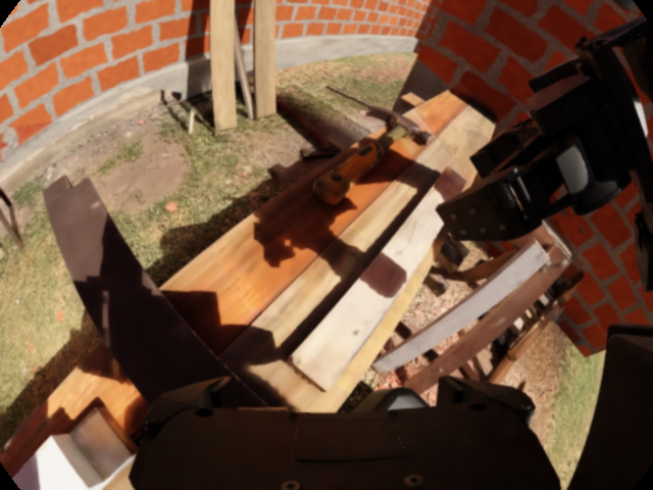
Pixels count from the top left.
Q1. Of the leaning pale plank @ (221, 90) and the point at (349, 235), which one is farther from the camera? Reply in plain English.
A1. It would be the leaning pale plank @ (221, 90).

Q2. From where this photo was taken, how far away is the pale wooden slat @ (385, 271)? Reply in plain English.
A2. Looks like 0.301 m.

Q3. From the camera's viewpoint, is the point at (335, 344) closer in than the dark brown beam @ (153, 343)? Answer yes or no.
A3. No

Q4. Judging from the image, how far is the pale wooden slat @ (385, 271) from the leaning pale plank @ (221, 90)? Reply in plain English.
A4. Estimated: 1.450 m.

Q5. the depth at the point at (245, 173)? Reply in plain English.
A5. Roughly 1.255 m from the viewpoint.

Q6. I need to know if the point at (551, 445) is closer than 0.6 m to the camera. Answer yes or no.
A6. No

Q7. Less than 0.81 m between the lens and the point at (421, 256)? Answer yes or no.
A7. Yes

